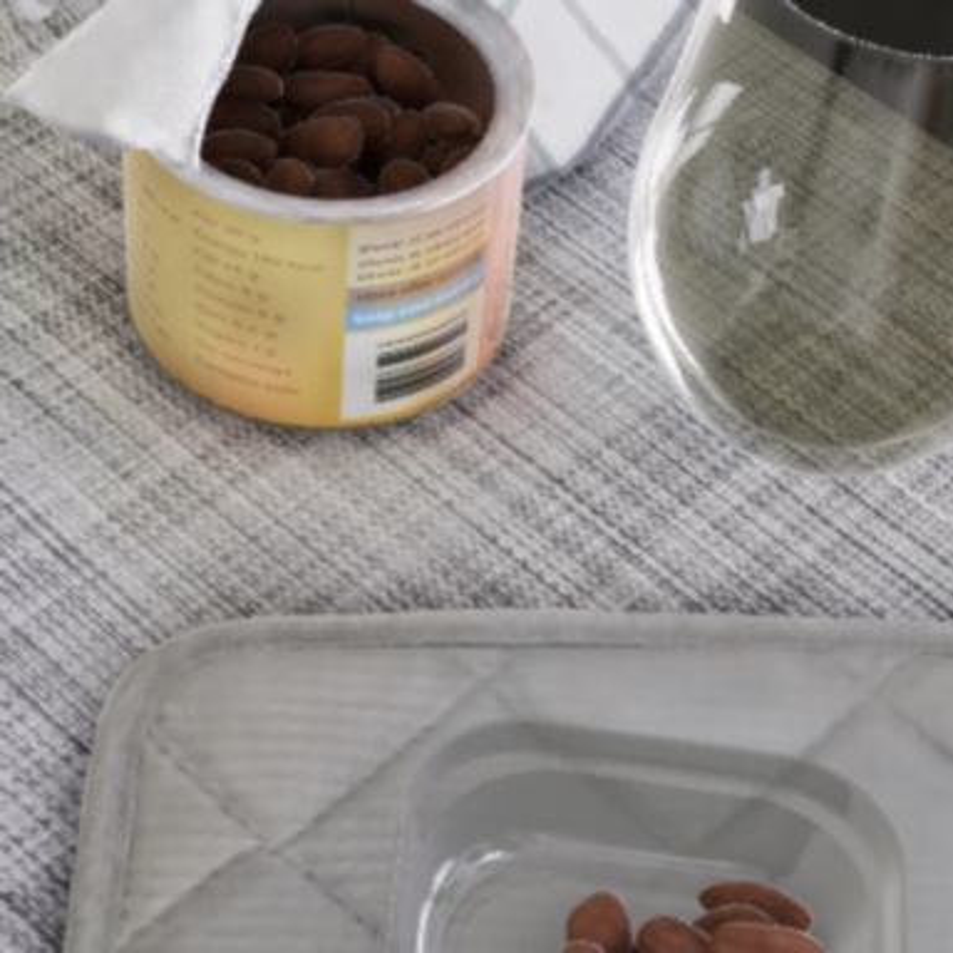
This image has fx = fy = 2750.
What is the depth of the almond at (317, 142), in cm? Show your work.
Real size ≈ 1.1 cm
Opposite edges: (317, 119), (317, 171)
Size in the image = 171 − 119 = 52 px
Depth = focal length × real size / size in the image = 2750 × 1.1 / 52 = 58.2 cm
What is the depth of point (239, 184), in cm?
53.7
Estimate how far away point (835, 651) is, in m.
0.541
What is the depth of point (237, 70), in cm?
58.4
